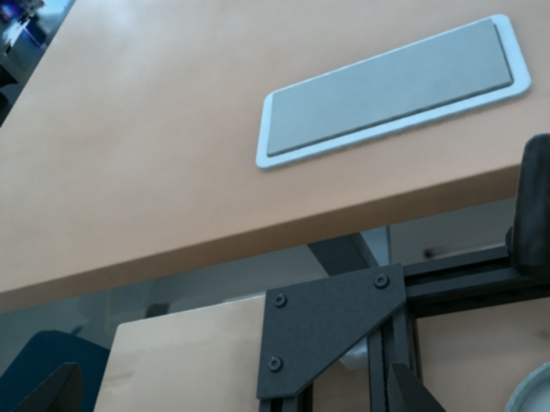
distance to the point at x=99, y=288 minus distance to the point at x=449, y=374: 180 mm
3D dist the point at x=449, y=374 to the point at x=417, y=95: 184 mm
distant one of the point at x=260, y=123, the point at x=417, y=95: the point at x=260, y=123
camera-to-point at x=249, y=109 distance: 451 mm
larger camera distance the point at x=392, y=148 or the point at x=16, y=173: the point at x=16, y=173
